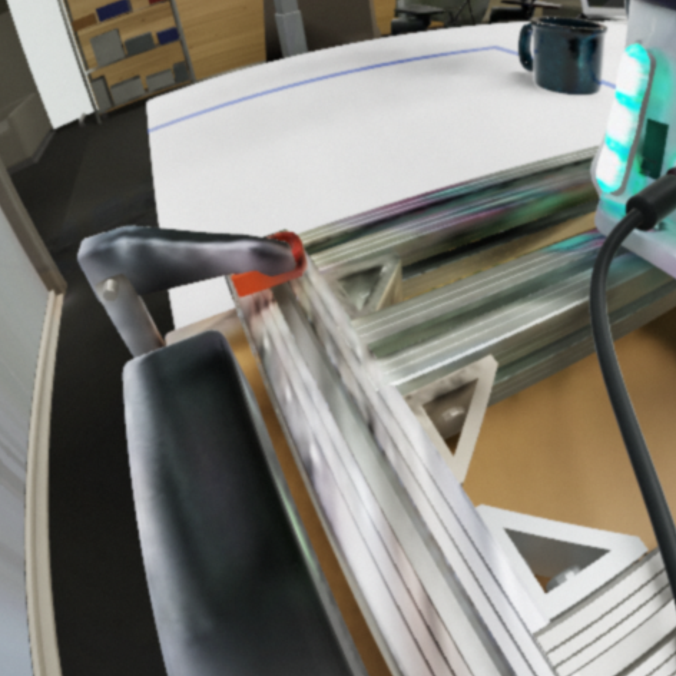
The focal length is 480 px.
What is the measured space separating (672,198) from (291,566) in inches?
7.08

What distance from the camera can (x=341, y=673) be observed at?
89mm

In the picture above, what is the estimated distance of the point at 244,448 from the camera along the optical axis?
0.444 feet

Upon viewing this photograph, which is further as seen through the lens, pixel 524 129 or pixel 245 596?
pixel 524 129

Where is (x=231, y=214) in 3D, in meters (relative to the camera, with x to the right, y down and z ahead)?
(-0.090, -0.104, 0.387)

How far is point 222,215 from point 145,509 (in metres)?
0.307

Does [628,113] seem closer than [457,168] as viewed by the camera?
Yes

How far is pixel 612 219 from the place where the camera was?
0.188m

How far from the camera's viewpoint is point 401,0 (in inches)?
61.15

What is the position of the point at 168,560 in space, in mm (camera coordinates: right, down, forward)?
(-45, 59, 112)

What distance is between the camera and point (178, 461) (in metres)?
0.135

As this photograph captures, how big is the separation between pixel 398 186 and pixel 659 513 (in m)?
0.328

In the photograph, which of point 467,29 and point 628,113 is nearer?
point 628,113

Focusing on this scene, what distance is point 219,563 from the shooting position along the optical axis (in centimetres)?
11.1

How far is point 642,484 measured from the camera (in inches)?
4.09

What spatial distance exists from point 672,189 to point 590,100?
460 mm

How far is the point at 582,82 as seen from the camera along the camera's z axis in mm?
490
